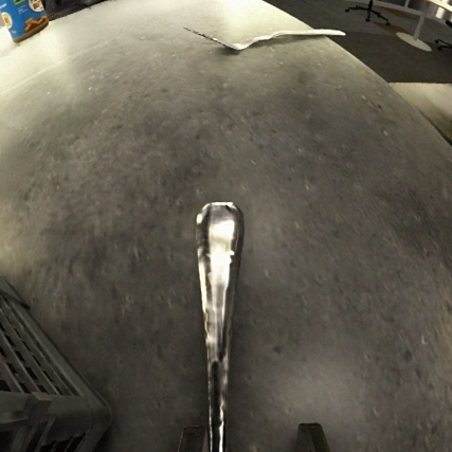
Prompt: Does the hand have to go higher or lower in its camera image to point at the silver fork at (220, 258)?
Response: The gripper should go up.

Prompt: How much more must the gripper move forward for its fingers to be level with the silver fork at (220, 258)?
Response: I'd say 37 mm.

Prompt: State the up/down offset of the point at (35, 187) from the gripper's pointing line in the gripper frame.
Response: Jog 96 mm up.

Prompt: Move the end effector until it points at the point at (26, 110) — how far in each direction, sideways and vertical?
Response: 184 mm left and 174 mm up, roughly.

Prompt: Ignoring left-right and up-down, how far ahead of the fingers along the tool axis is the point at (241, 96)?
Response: Estimated 101 mm.

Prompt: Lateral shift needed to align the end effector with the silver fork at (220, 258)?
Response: Just about 11 mm left.

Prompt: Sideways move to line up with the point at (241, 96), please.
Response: Roughly 2 mm left for the point at (241, 96).

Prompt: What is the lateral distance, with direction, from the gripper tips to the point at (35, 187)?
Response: It's 123 mm left.

